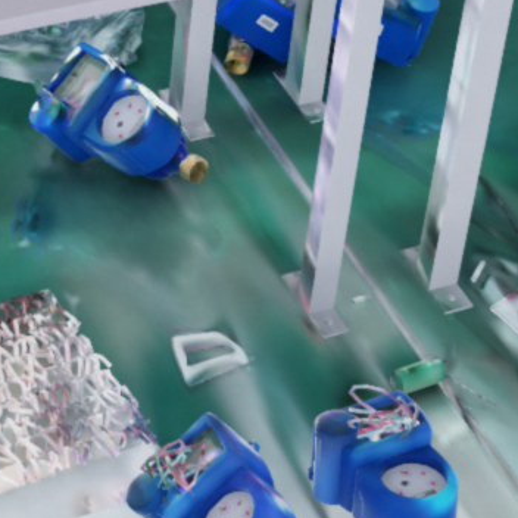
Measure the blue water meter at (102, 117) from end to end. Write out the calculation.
Actual size ≈ 16.8 cm
Opposite edges: (54, 75), (170, 176)
Size in the image = √((170 − 54)² + (176 − 75)²) = 154 px
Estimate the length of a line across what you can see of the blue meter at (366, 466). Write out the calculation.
Actual size ≈ 13.2 cm
Opposite edges: (310, 466), (451, 466)
Size in the image = 451 − 310 = 141 px
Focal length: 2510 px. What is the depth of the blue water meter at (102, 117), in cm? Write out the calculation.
Depth = focal length × actual size / size in the image = 2510 × 16.8 / 154 = 273.8 cm
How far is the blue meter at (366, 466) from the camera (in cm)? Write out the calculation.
Depth = focal length × actual size / size in the image = 2510 × 13.2 / 141 = 235.0 cm
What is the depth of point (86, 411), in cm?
238.4
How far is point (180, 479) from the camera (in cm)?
226.0
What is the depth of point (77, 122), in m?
2.69
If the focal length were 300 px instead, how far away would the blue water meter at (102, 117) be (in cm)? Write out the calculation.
Depth = focal length × actual size / size in the image = 300 × 16.8 / 154 = 32.7 cm
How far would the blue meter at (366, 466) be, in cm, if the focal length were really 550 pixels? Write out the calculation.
Depth = focal length × actual size / size in the image = 550 × 13.2 / 141 = 51.5 cm
